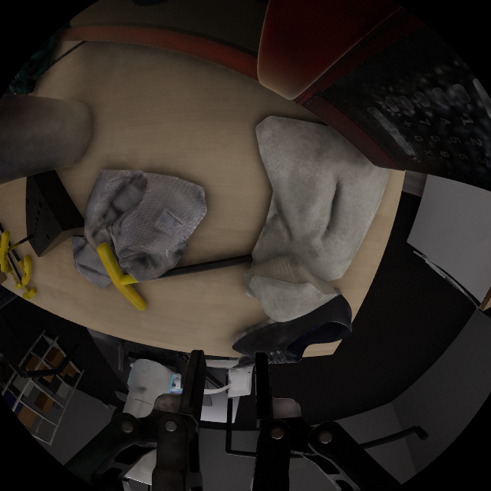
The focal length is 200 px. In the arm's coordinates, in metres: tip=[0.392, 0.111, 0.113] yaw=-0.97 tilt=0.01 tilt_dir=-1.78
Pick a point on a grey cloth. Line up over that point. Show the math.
Grey cloth: at (160, 215)
Where the gripper would land: (237, 238)
Offset right in the picture ≈ -0.082 m
Offset up in the picture ≈ 0.043 m
Picture right, in the arm's axes = (cos(yaw), sin(yaw)) = (cos(-0.97), sin(-0.97)) = (0.565, -0.825)
Picture up, in the arm's axes = (-sin(yaw), cos(yaw)) = (0.825, 0.565)
Move = offset right · picture right + offset up · picture up = -0.082 · (0.565, -0.825) + 0.043 · (0.825, 0.565) = (-0.011, 0.092) m
Target = tip + move = (0.392, 0.111) + (-0.011, 0.092) = (0.381, 0.203) m
Distance to move = √((-0.011)² + 0.092²) = 0.093 m
Lined up already (within 0.02 m)? 0.093 ≥ 0.02, so no
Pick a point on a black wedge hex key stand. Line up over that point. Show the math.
Black wedge hex key stand: at (46, 201)
Where the gripper would land: (237, 238)
Offset right in the picture ≈ -0.274 m
Offset up in the picture ≈ 0.082 m
Picture right, in the arm's axes = (cos(yaw), sin(yaw)) = (cos(-0.97), sin(-0.97)) = (0.565, -0.825)
Picture up, in the arm's axes = (-sin(yaw), cos(yaw)) = (0.825, 0.565)
Move = offset right · picture right + offset up · picture up = -0.274 · (0.565, -0.825) + 0.082 · (0.825, 0.565) = (-0.087, 0.272) m
Target = tip + move = (0.392, 0.111) + (-0.087, 0.272) = (0.305, 0.383) m
Distance to move = √((-0.087)² + 0.272²) = 0.286 m
Lined up already (within 0.02 m)? 0.286 ≥ 0.02, so no
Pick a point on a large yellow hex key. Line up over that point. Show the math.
Large yellow hex key: at (123, 283)
Where the gripper would land: (237, 238)
Offset right in the picture ≈ -0.172 m
Offset up in the picture ≈ -0.059 m
Picture right, in the arm's axes = (cos(yaw), sin(yaw)) = (cos(-0.97), sin(-0.97)) = (0.565, -0.825)
Picture up, in the arm's axes = (-sin(yaw), cos(yaw)) = (0.825, 0.565)
Move = offset right · picture right + offset up · picture up = -0.172 · (0.565, -0.825) + (-0.059) · (0.825, 0.565) = (-0.146, 0.109) m
Target = tip + move = (0.392, 0.111) + (-0.146, 0.109) = (0.246, 0.220) m
Distance to move = √((-0.146)² + 0.109²) = 0.182 m
Lined up already (within 0.02 m)? 0.182 ≥ 0.02, so no
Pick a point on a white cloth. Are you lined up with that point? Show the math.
White cloth: at (308, 255)
Where the gripper would land: (237, 238)
Offset right in the picture ≈ 0.083 m
Offset up in the picture ≈ -0.006 m
Picture right, in the arm's axes = (cos(yaw), sin(yaw)) = (cos(-0.97), sin(-0.97)) = (0.565, -0.825)
Picture up, in the arm's axes = (-sin(yaw), cos(yaw)) = (0.825, 0.565)
Move = offset right · picture right + offset up · picture up = 0.083 · (0.565, -0.825) + (-0.006) · (0.825, 0.565) = (0.042, -0.072) m
Target = tip + move = (0.392, 0.111) + (0.042, -0.072) = (0.434, 0.039) m
Distance to move = √(0.042² + (-0.072)²) = 0.083 m
Lined up (within 0.02 m)? 0.083 ≥ 0.02, so no
